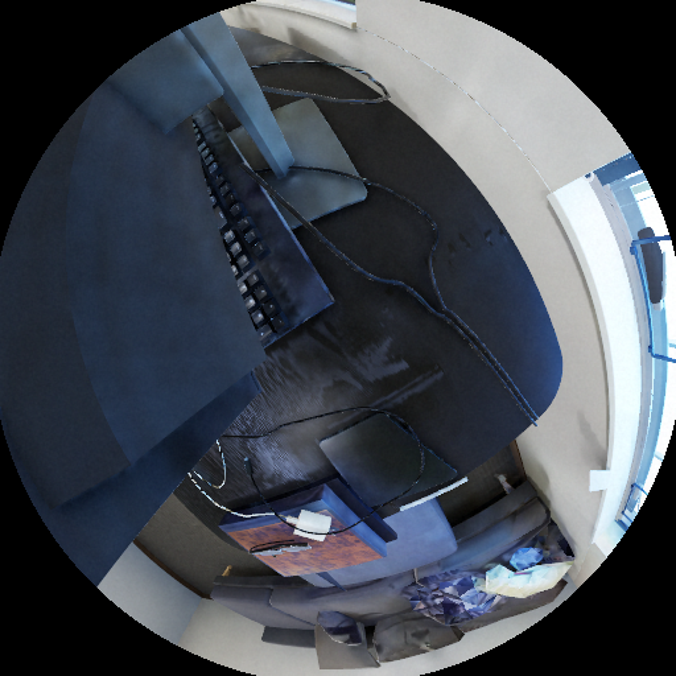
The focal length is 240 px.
Taking depth into account, the black cable located at x=246, y=464 and the glasses located at x=300, y=545 are 155 millimeters apart.
By my estimate, the black cable located at x=246, y=464 is 316 millimeters from the camera.
By my estimate, the glasses located at x=300, y=545 are 261 millimeters from the camera.
The camera sees the white charger plug located at x=314, y=520 at a depth of 256 millimeters.
The estimated depth of the surface at x=275, y=481 from the camera is 330 millimeters.
For the surface at x=346, y=404 versus the surface at x=131, y=161, the deeper object is the surface at x=346, y=404.
Measured from the camera, the surface at x=511, y=436 is 292 millimeters away.
Of the surface at x=236, y=534 and the surface at x=349, y=148, the camera is closer to the surface at x=349, y=148.
